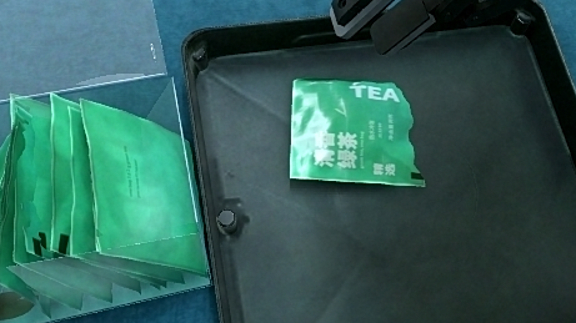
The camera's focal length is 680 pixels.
The camera sees the green sachet at pixel (346, 121) at a depth of 48.6 centimeters.
Of the surface at (557, 11) and the surface at (39, 172), the more distant from the viewpoint is the surface at (557, 11).
From where the picture was taken, the surface at (410, 216) is about 46.7 centimeters away.
Along the camera's viewing axis, the surface at (304, 252) is 45.1 centimeters out.
The green sachet at pixel (346, 121) and the surface at (210, 286) are 14.9 centimeters apart.
